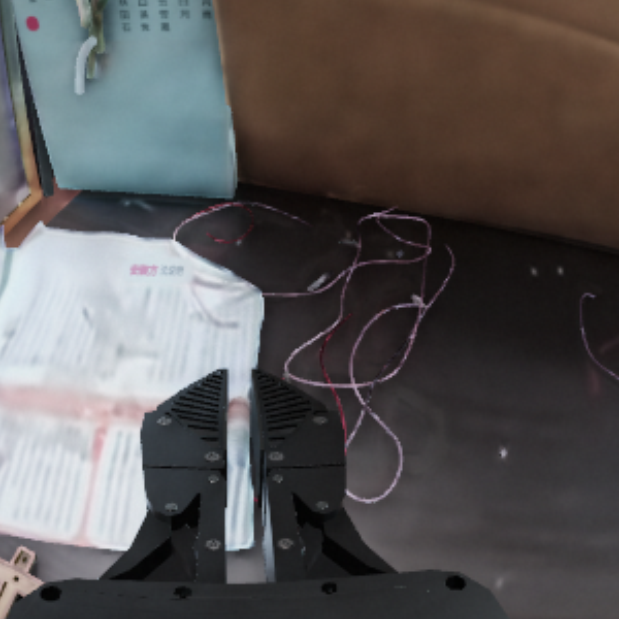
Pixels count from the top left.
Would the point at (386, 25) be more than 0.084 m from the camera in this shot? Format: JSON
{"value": true}
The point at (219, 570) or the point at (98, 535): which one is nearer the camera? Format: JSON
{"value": "point at (219, 570)"}
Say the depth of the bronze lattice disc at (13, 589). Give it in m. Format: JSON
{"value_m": 0.139}
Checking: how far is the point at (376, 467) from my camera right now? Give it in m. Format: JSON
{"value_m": 0.212}
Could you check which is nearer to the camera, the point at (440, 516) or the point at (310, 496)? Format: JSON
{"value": "point at (310, 496)"}
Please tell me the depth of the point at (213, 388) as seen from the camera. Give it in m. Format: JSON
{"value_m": 0.181}
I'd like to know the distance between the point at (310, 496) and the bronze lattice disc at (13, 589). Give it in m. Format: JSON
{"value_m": 0.137}
